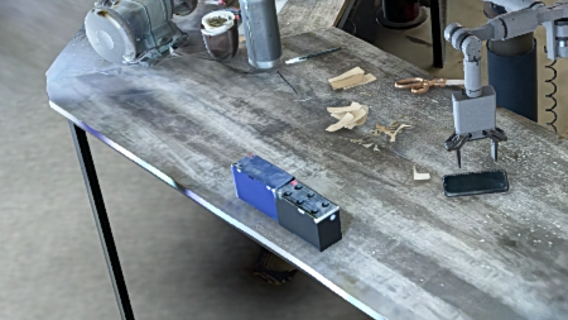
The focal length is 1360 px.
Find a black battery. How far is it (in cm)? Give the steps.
Location: (323, 228)
Endpoints: (274, 192), (343, 238)
Size in the image = sqrt((343 - 274)^2 + (238 - 192)^2) = 83 px
Real size: about 19.1 cm
Distance = focal length * real size / size in the image = 1360 * 19.1 / 83 = 313.0 cm
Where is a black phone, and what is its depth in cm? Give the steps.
Location: (458, 185)
Endpoints: (443, 186), (508, 180)
Size in the image = sqrt((508 - 443)^2 + (186 - 180)^2) = 65 px
Real size: about 15.7 cm
Distance = focal length * real size / size in the image = 1360 * 15.7 / 65 = 328.5 cm
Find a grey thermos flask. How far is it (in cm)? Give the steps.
Location: (265, 56)
Endpoints: (242, 22), (277, 16)
Size in the image = sqrt((277 - 242)^2 + (22 - 16)^2) = 36 px
Real size: about 9.6 cm
Distance = focal length * real size / size in the image = 1360 * 9.6 / 36 = 362.7 cm
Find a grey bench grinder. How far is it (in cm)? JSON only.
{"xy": [142, 10], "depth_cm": 376.1}
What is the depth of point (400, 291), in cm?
299.9
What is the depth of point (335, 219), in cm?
310.8
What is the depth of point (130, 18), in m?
3.749
